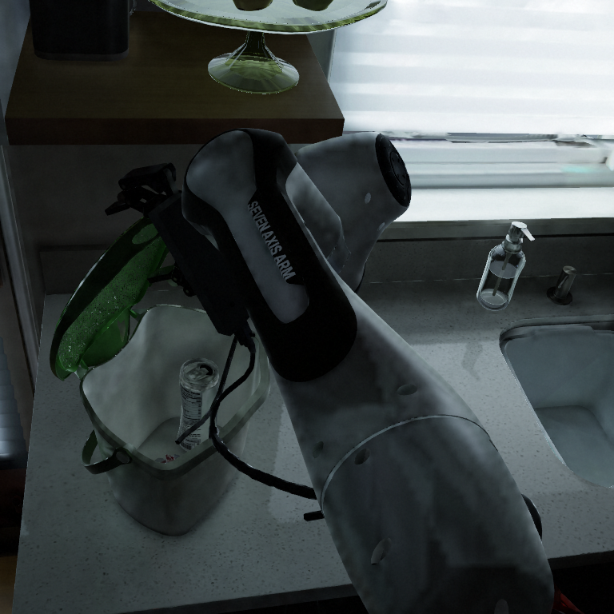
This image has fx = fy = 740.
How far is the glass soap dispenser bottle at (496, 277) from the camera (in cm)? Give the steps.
Real span ≈ 6.3 cm
Endpoints: (483, 273), (515, 283)
Span in the image = √((515 - 483)² + (283 - 273)²) = 34 px
Distance = focal length × real span / span in the image = 740 × 6.3 / 34 = 137.1 cm
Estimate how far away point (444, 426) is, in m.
0.405
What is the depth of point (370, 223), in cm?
62.7
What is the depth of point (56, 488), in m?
1.070
